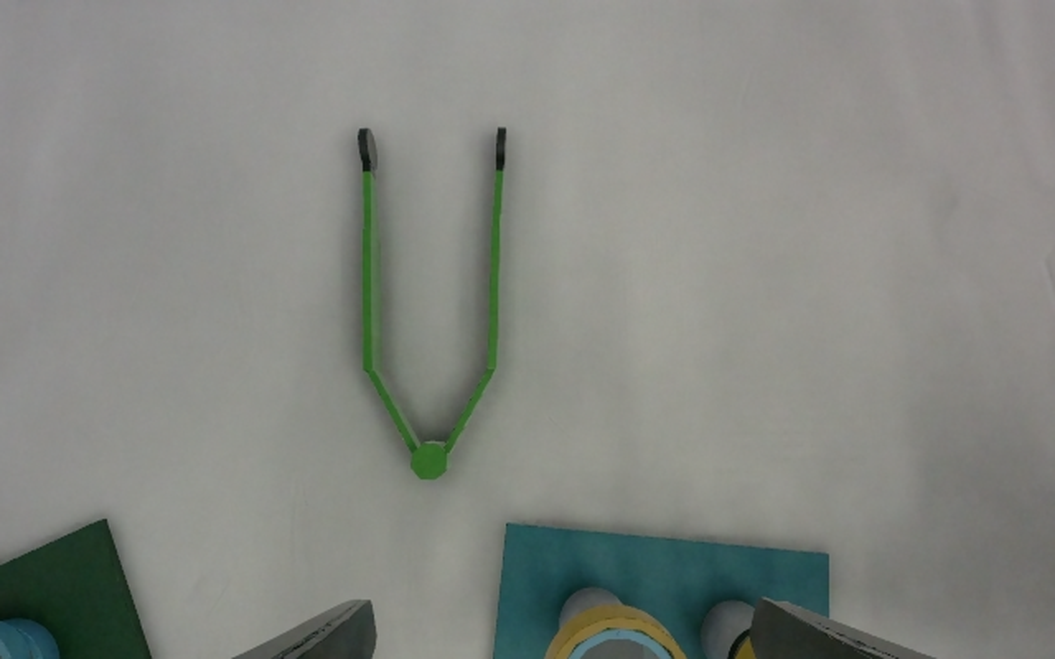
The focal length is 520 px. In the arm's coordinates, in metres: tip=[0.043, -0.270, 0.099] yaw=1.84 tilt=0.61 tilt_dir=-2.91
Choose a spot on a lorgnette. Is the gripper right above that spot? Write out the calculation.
Lorgnette: pixel (562, 638)
Where the gripper would land: (533, 482)
Gap right in the picture ≈ 0.007 m
Gap up in the picture ≈ -0.039 m
Picture right, in the arm's axes = (cos(yaw), sin(yaw)) = (cos(1.84), sin(1.84)) = (-0.266, 0.964)
Picture up, in the arm's axes = (-sin(yaw), cos(yaw)) = (-0.964, -0.266)
Move = gap right × picture right + gap up × picture up = 0.007 × (-0.266, 0.964) + (-0.039) × (-0.964, -0.266) = (0.036, 0.017) m
New position = tip + move = (0.043, -0.270) + (0.036, 0.017) = (0.079, -0.253) m
Length of the move = √(0.036² + 0.017²) = 0.040 m
Lined up (within 0.02 m)? 0.040 ≥ 0.02, so no
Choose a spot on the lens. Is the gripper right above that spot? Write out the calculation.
Lens: pixel (40, 635)
Where the gripper would land: (533, 482)
Gap right in the picture ≈ -0.204 m
Gap up in the picture ≈ -0.059 m
Picture right, in the arm's axes = (cos(yaw), sin(yaw)) = (cos(1.84), sin(1.84)) = (-0.266, 0.964)
Picture up, in the arm's axes = (-sin(yaw), cos(yaw)) = (-0.964, -0.266)
Move = gap right × picture right + gap up × picture up = -0.204 × (-0.266, 0.964) + (-0.059) × (-0.964, -0.266) = (0.111, -0.181) m
New position = tip + move = (0.043, -0.270) + (0.111, -0.181) = (0.154, -0.451) m
Length of the move = √(0.111² + (-0.181)²) = 0.212 m
Lined up (within 0.02 m)? 0.212 ≥ 0.02, so no
